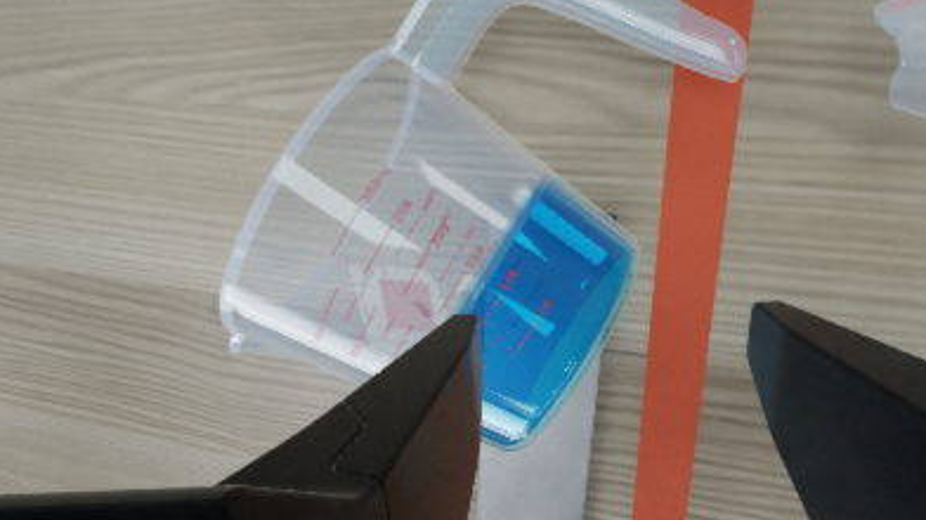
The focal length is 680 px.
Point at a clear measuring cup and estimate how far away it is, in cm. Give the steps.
Position in the image: (409, 232)
Edges: (317, 104), (639, 267)
Size in pixels = √((639 - 317)² + (267 - 104)²) = 361 px
Actual size ≈ 8.7 cm
Distance from the camera = focal length × actual size / size in pixels = 680 × 8.7 / 361 = 16.4 cm
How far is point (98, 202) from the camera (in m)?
0.284
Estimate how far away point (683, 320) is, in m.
0.228
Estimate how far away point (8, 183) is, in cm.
29.5
